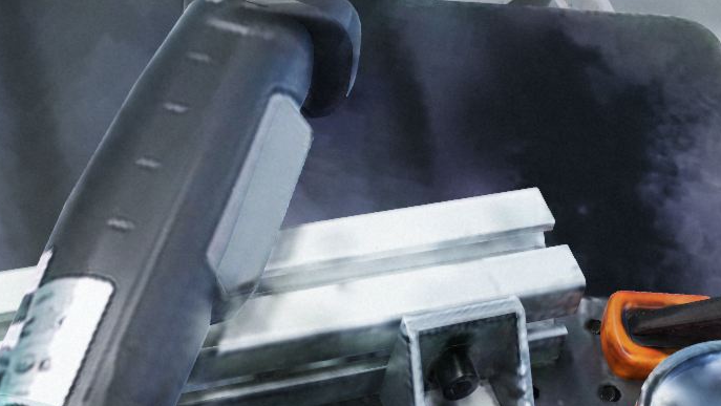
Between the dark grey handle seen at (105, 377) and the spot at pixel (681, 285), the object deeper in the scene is the spot at pixel (681, 285).
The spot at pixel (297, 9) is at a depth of 498 mm.
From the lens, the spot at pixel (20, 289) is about 446 mm away.
